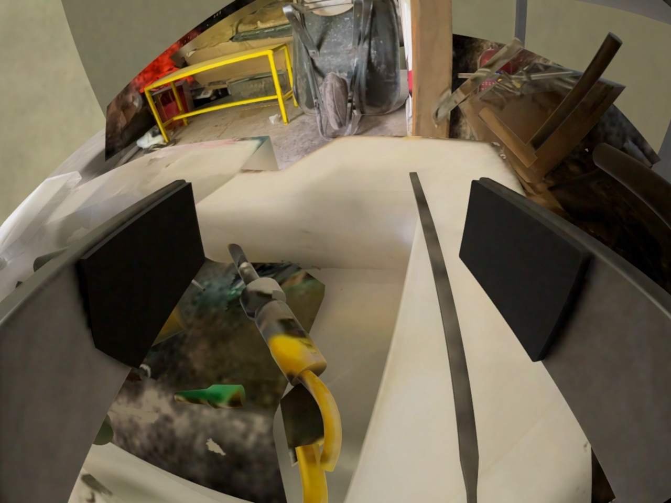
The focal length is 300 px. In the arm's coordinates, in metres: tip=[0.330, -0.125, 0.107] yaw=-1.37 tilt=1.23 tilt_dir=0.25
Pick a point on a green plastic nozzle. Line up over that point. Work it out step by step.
Green plastic nozzle: pixel (209, 396)
Where the gripper would land: (361, 377)
Gap right in the picture ~ -0.102 m
Gap up in the picture ~ -0.024 m
Picture right, in the arm's axes = (cos(yaw), sin(yaw)) = (cos(-1.37), sin(-1.37)) = (0.199, -0.980)
Picture up, in the arm's axes = (-sin(yaw), cos(yaw)) = (0.980, 0.199)
Move = gap right * picture right + gap up * picture up = -0.102 * (0.199, -0.980) + (-0.024) * (0.980, 0.199) = (-0.044, 0.095) m
New position = tip + move = (0.330, -0.125) + (-0.044, 0.095) = (0.286, -0.030) m
Length of the move = sqrt((-0.044)**2 + 0.095**2) = 0.105 m
Lined up before moving (within 0.02 m)? 0.105 >= 0.02, so no
